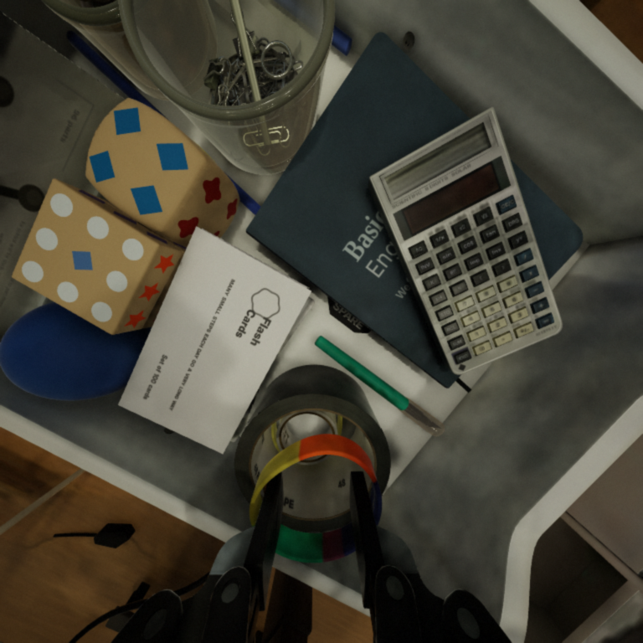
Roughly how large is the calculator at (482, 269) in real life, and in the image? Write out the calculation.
Actual size ≈ 13.3 cm
Edges: (428, 142), (517, 350)
Size in the image = √((517 - 428)² + (350 - 142)²) = 226 px
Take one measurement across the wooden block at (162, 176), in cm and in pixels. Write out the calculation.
Actual size ≈ 4.9 cm
Edges: (132, 218), (191, 139)
Size in the image = √((191 - 132)² + (218 - 139)²) = 99 px
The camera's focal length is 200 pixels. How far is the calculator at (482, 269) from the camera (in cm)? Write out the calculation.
Distance from the camera = focal length × actual size / size in the image = 200 × 13.3 / 226 = 11.8 cm
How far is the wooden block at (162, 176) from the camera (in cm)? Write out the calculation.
Distance from the camera = focal length × actual size / size in the image = 200 × 4.9 / 99 = 9.9 cm
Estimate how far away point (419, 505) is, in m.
0.15
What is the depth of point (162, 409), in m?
0.13
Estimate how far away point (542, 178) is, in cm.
13.3
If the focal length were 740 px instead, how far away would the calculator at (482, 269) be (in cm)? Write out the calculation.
Distance from the camera = focal length × actual size / size in the image = 740 × 13.3 / 226 = 43.5 cm
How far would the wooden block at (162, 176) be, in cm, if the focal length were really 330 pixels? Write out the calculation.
Distance from the camera = focal length × actual size / size in the image = 330 × 4.9 / 99 = 16.3 cm
